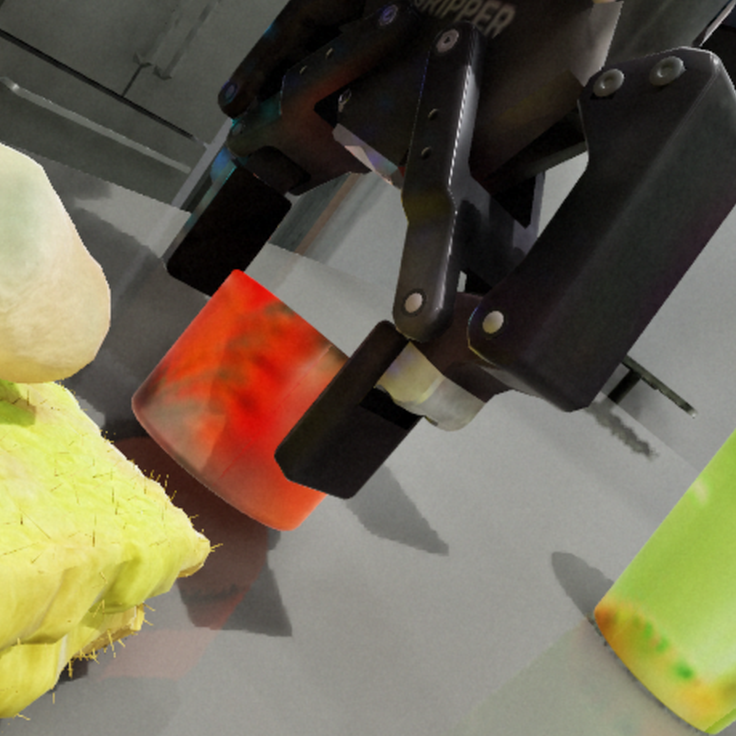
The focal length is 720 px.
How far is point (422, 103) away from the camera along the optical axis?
14.6 cm

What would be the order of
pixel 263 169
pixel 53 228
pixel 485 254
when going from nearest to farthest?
pixel 53 228 → pixel 485 254 → pixel 263 169

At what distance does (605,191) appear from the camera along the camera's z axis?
0.374 feet

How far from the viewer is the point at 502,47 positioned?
146 mm

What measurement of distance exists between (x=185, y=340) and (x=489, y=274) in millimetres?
76

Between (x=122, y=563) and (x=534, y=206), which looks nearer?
(x=122, y=563)

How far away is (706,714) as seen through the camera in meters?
0.28

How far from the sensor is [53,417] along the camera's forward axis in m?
0.11

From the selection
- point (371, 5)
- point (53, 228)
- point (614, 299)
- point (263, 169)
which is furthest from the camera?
point (263, 169)

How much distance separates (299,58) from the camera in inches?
8.36

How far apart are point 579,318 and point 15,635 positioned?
0.297ft

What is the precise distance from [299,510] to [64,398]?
66mm

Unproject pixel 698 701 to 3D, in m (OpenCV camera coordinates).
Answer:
(0.128, 0.129, 0.276)

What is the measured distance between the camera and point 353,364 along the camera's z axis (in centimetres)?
14.1

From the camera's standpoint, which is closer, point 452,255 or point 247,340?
point 452,255

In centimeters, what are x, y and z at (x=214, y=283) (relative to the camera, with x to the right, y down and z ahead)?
(-4.6, -2.6, 21.9)

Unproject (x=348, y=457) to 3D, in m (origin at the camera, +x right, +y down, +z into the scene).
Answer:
(-0.004, 0.019, 0.149)

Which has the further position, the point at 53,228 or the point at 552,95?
the point at 552,95

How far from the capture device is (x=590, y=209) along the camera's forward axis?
114mm

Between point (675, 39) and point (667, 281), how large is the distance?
0.06 metres

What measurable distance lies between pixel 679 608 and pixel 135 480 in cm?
24.2

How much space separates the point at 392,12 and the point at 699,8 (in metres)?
0.07

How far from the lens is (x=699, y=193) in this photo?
120 millimetres
